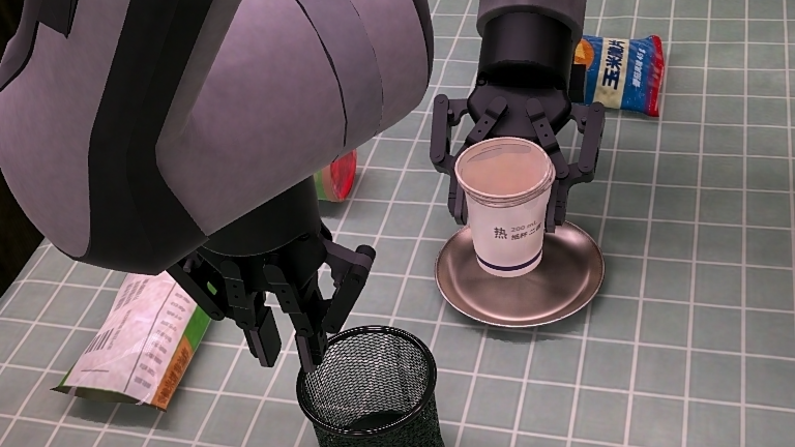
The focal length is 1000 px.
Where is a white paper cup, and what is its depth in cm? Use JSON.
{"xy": [500, 248], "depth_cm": 78.3}
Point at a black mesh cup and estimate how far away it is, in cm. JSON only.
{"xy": [382, 422], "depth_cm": 73.8}
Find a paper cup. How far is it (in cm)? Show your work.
Pixel: (513, 177)
Endpoints: (455, 174), (549, 162)
Size in pixels = √((549 − 455)² + (174 − 162)²) = 95 px
Physical size ≈ 7.2 cm
Depth = focal length × physical size / size in pixels = 1000 × 7.2 / 95 = 75.8 cm
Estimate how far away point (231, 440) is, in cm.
74.7
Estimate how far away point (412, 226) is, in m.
0.90
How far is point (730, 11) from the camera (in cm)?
109.7
